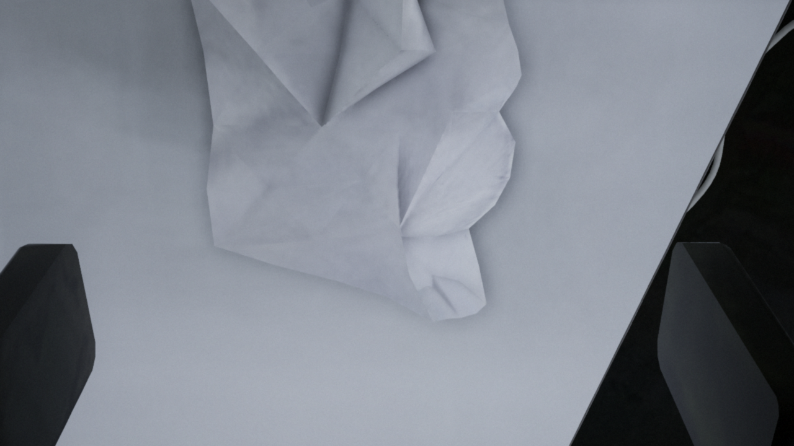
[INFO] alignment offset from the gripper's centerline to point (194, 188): left by 5 centimeters / down by 2 centimeters
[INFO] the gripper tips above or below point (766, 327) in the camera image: above
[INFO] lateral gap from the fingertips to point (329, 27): left by 1 centimeter
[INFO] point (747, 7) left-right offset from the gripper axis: right by 8 centimeters
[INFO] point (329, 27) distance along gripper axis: 5 centimeters
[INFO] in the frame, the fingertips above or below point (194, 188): below
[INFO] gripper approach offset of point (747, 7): 7 centimeters
